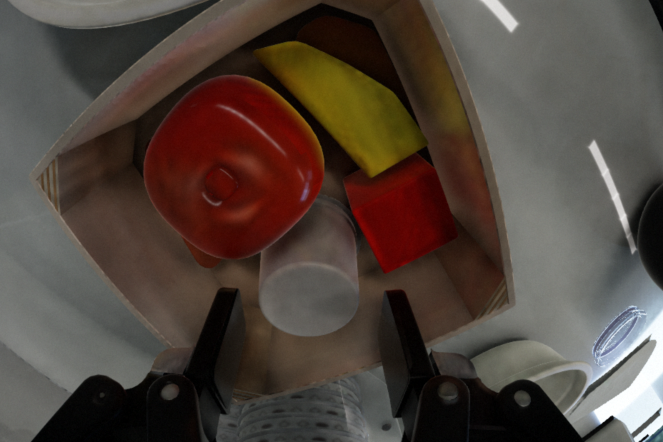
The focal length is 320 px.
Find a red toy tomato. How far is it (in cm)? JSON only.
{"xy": [249, 158], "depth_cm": 7.6}
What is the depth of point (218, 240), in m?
0.086
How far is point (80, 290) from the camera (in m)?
0.174
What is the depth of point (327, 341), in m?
0.133
